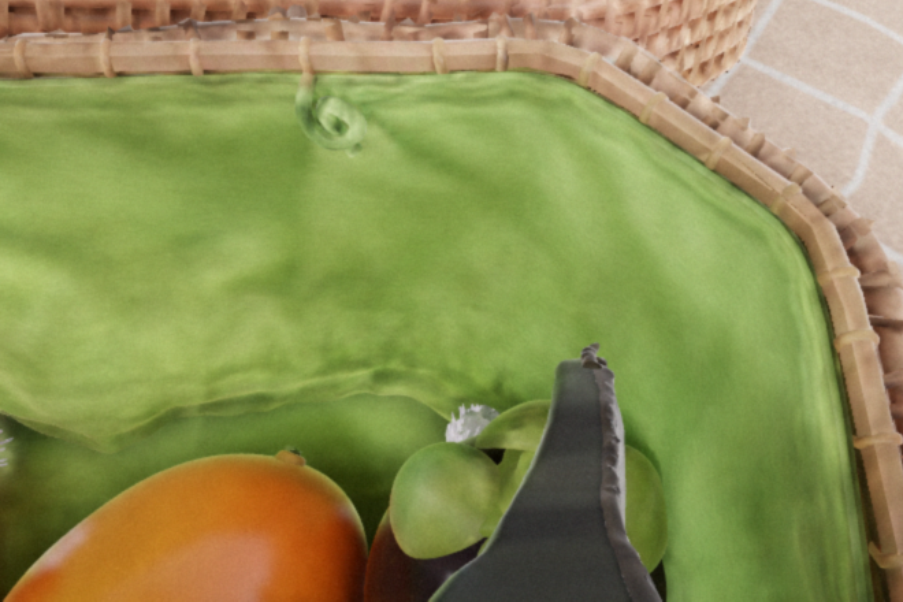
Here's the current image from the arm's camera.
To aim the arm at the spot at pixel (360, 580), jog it 6.8 cm to the left and 7.3 cm down.
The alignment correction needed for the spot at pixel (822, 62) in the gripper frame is 6.2 cm to the right and 1.6 cm down.
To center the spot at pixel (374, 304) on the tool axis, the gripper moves 6.7 cm to the left and 3.5 cm down.
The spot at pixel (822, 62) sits 22.4 cm from the gripper's fingertips.
